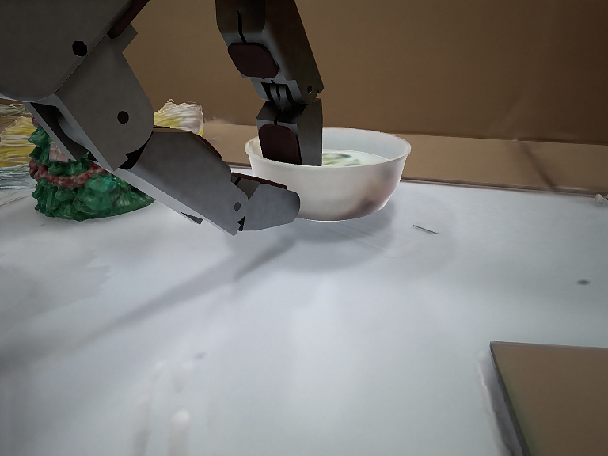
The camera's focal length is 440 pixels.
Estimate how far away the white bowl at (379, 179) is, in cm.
30.6
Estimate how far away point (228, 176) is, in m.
0.228
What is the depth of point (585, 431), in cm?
15.9
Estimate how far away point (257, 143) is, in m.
0.349
